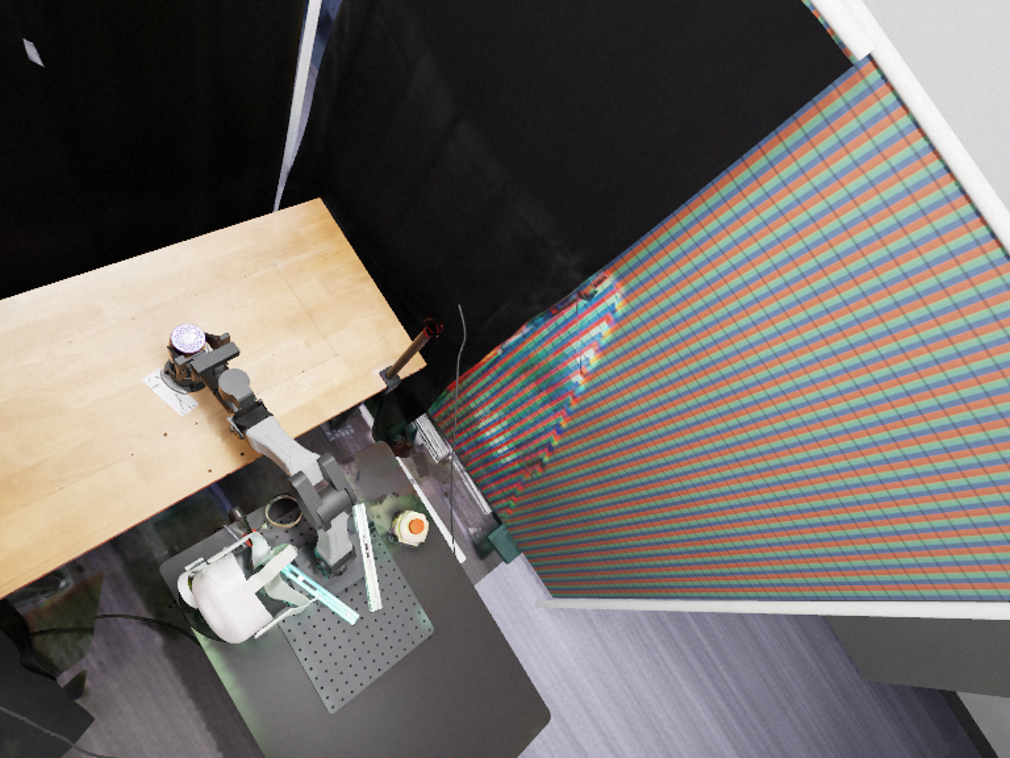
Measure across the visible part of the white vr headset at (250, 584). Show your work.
Real size: about 18.7 cm
Endpoints: (228, 546), (274, 624)
Apparent size = sqrt((274 - 228)^2 + (624 - 546)^2) = 91 px
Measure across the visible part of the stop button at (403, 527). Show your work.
Real size: about 10.6 cm
Endpoints: (390, 524), (427, 533)
Apparent size = sqrt((427 - 390)^2 + (533 - 524)^2) = 38 px
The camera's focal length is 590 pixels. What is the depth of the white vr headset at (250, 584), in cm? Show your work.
Depth = focal length * real size / apparent size = 590 * 18.7 / 91 = 121.2 cm
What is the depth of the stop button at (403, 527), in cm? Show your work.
Depth = focal length * real size / apparent size = 590 * 10.6 / 38 = 164.6 cm
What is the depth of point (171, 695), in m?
1.93
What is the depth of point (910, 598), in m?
1.23
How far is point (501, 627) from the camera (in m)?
2.49
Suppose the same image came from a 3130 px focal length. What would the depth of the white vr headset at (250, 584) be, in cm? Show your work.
Depth = focal length * real size / apparent size = 3130 * 18.7 / 91 = 643.2 cm
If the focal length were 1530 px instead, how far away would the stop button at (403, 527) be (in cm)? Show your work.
Depth = focal length * real size / apparent size = 1530 * 10.6 / 38 = 426.8 cm
